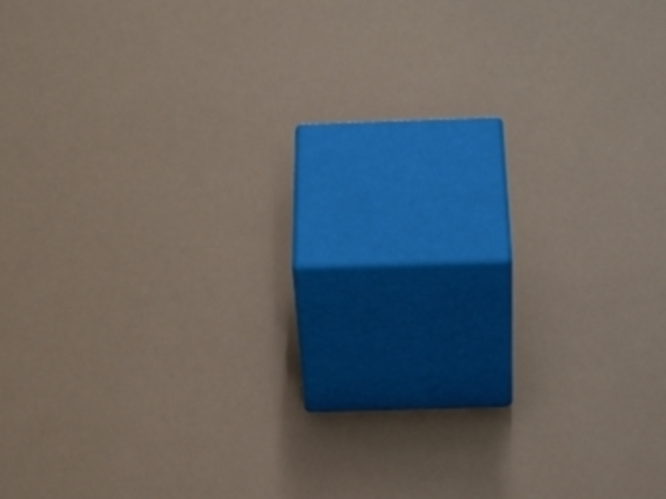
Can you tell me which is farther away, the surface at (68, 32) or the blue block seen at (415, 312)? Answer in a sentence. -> The surface at (68, 32), it's more distant.
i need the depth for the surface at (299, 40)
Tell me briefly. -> 69.8 cm from the camera.
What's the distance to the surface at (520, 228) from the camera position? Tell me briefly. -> Roughly 63.9 cm from the viewpoint.
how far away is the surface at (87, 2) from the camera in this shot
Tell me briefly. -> 71.6 cm, roughly.
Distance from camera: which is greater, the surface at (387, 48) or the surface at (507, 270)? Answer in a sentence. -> The surface at (387, 48), it's more distant.
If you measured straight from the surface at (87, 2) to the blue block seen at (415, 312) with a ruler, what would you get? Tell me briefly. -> Somewhere around 19.2 cm.
